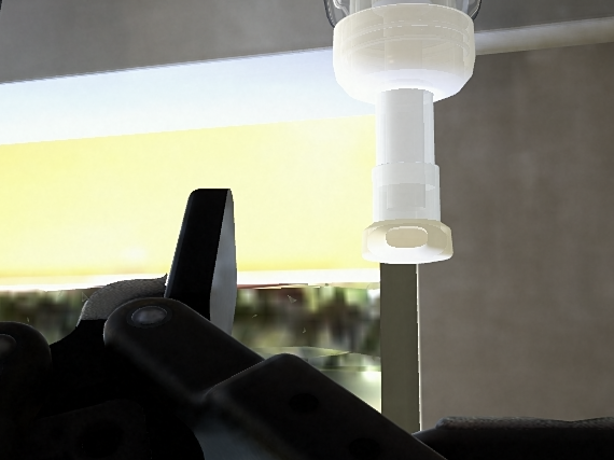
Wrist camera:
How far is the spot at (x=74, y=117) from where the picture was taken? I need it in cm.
42
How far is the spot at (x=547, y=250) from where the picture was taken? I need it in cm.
32
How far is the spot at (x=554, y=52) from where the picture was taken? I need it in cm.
32
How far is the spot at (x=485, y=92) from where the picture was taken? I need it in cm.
33
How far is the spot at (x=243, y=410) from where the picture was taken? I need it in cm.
9
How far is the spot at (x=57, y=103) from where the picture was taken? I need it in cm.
39
